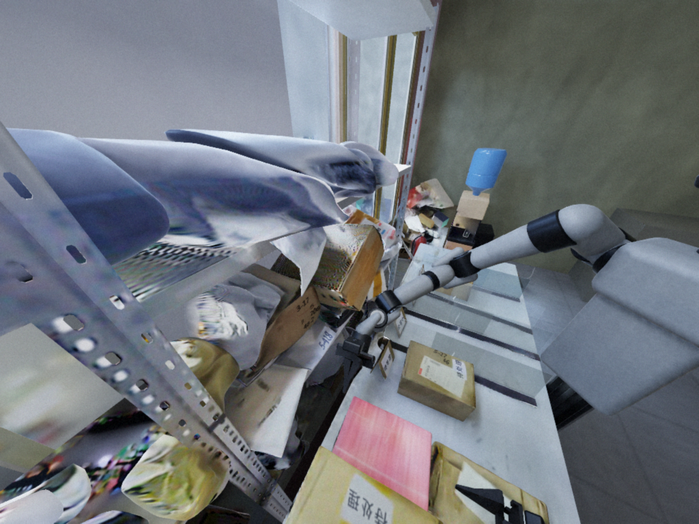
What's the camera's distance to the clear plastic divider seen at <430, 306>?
Relative to the camera, the clear plastic divider seen at <430, 306> sits at a depth of 967 mm.
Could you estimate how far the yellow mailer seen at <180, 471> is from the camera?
The distance between the lens and the yellow mailer seen at <180, 471> is 289 mm.
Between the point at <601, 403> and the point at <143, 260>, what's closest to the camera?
Comparing the point at <601, 403> and the point at <143, 260>, the smaller distance from the camera belongs to the point at <143, 260>.
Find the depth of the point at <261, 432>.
The point at <261, 432> appears at a camera distance of 454 mm.
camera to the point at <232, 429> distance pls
The estimated depth of the point at <232, 429> from the camera is 366 mm.
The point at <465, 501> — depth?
The distance from the camera to the point at <465, 501> is 443 mm.
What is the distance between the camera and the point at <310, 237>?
The point at <310, 237> is at a depth of 318 mm.
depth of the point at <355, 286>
Along the camera's viewing axis, the point at <355, 286> is 583 mm out.
